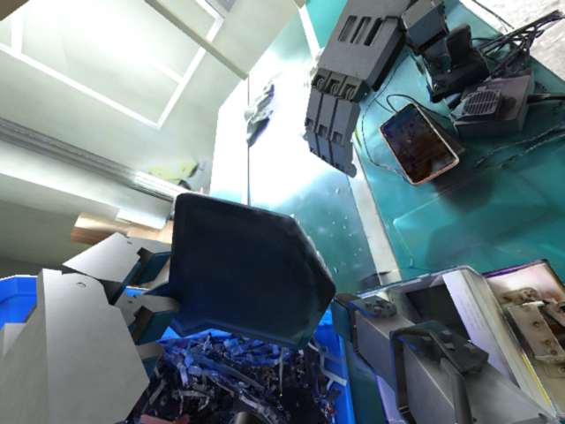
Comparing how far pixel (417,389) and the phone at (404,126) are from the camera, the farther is the phone at (404,126).
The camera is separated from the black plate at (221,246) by 15.6 centimeters.
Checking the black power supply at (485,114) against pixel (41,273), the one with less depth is pixel (41,273).
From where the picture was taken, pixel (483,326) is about 20.7 centimeters away.
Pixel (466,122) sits 37.6 centimeters from the camera.
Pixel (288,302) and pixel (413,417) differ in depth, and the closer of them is pixel (413,417).
